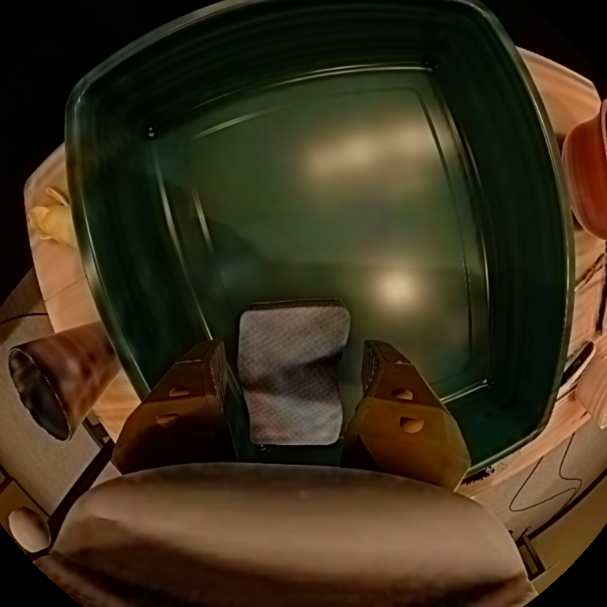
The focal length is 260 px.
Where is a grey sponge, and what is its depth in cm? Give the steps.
Pixel: (274, 355)
Edge pixels: (237, 371), (338, 371)
Apparent span = 338 − 237 = 101 px
Actual span ≈ 6.7 cm
Distance from the camera = focal length × actual span ÷ apparent span = 260 × 6.7 ÷ 101 = 17.2 cm
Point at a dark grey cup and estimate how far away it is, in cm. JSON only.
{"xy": [68, 392], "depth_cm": 10.3}
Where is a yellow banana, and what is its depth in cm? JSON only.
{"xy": [47, 219], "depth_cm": 13.5}
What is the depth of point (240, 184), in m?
0.157
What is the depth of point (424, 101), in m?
0.137
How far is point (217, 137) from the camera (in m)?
0.147
